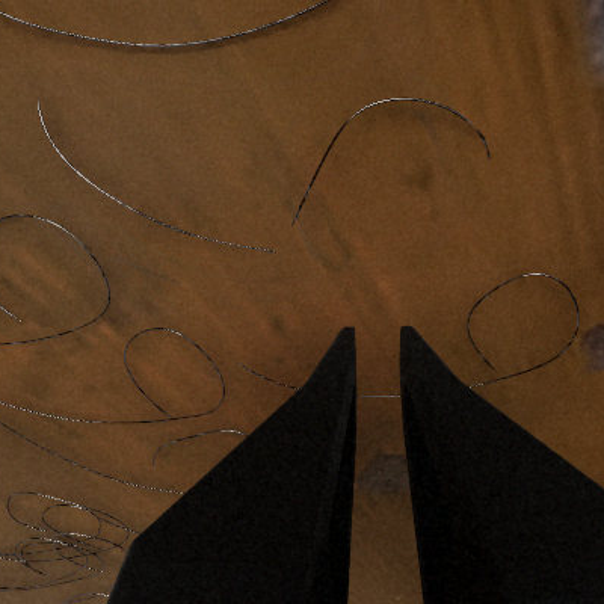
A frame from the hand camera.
Operator: Determine how far the end effector tips are from point (269, 358).
Robot: Around 2.9 inches, I'd say.
Operator: Is point (43, 328) inside 13 inches of the manipulator's finger tips? (Y/N)
Robot: Y.
Operator: Tell me how far into the scene point (579, 88) sits, measured from the camera.
Robot: It's roughly 4.8 inches from the lens.
Operator: Give the horizontal offset in the image from the fingertips to point (579, 88).
Robot: I'd say 2.1 inches right.
